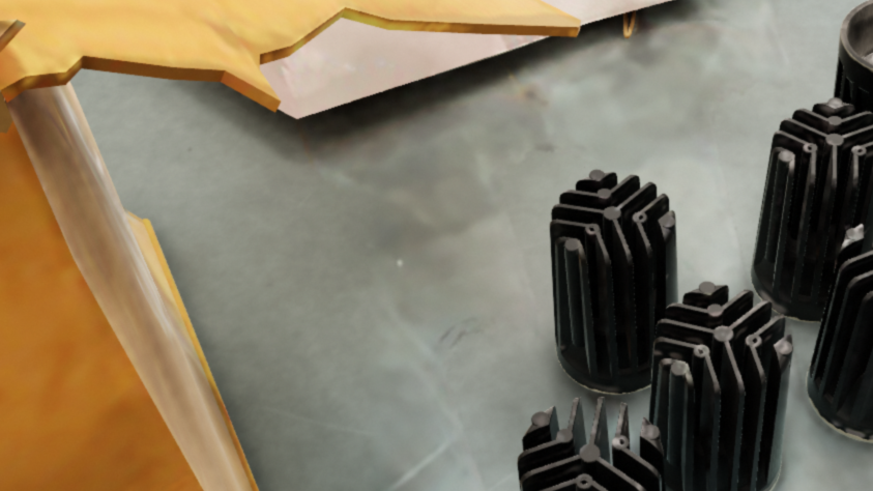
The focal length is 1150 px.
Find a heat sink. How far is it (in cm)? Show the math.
Location: (717, 436)
Opposite edges: (650, 392), (786, 406)
Size in the image = sqrt((786 - 650)**2 + (406 - 392)**2) = 137 px
True size ~ 4.5 cm
Depth = focal length * true size / size in the image = 1150 * 4.5 / 137 = 37.8 cm
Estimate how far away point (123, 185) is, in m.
0.528
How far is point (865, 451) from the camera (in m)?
0.422
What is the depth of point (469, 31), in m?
0.277
